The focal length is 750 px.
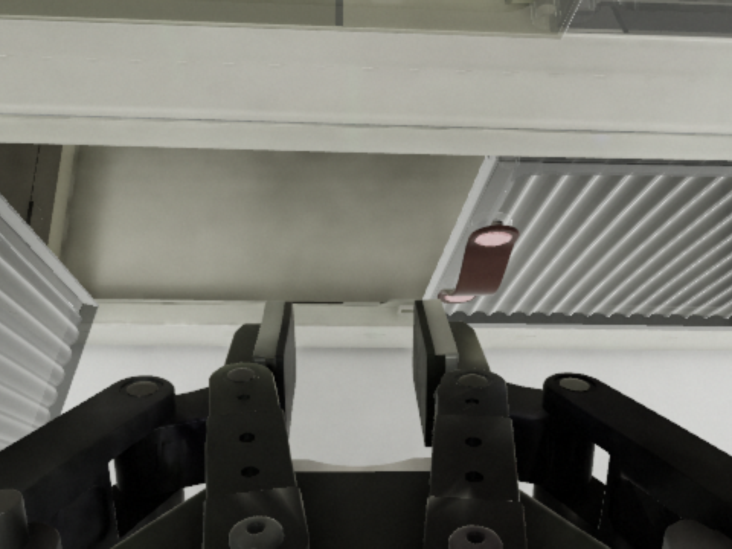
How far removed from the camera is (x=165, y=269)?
1.575 feet

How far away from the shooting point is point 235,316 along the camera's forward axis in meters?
0.432

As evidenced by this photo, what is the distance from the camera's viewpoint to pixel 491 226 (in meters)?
0.297

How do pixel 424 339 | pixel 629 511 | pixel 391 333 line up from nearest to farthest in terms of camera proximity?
pixel 629 511 → pixel 424 339 → pixel 391 333

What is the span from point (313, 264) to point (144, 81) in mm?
288

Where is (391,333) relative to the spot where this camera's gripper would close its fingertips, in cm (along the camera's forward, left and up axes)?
(26.0, -1.7, -2.1)

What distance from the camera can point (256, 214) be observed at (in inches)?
19.58

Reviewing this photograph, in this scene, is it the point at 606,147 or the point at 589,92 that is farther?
the point at 606,147

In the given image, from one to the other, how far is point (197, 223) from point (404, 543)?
417 mm

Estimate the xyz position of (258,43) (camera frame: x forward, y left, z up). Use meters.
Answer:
(0.190, 0.027, 0.059)

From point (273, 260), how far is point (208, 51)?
11.77 inches

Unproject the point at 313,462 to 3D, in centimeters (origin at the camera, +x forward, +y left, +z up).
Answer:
(11.6, 0.8, -2.9)

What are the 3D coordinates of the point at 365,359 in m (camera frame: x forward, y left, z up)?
(0.476, 0.001, -0.054)

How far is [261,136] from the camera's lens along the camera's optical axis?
0.761 ft

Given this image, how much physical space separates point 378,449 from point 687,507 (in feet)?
1.173

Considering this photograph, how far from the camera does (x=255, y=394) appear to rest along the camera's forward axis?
0.136m

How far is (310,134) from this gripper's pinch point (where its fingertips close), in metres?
0.073

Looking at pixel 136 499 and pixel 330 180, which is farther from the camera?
pixel 330 180

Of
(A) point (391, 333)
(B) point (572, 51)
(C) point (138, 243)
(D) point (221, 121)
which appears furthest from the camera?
(C) point (138, 243)

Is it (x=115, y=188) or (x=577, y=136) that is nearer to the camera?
(x=577, y=136)

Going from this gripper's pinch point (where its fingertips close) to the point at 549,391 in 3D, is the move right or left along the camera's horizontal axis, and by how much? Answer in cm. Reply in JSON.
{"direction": "right", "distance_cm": 3.6}

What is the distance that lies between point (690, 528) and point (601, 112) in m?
0.144

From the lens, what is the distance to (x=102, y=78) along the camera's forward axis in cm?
20.4

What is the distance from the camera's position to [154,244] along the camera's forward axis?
19.10 inches

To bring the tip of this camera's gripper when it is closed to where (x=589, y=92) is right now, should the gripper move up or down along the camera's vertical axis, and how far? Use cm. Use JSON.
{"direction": "up", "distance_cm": 6.5}

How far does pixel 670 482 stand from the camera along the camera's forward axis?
0.367 feet
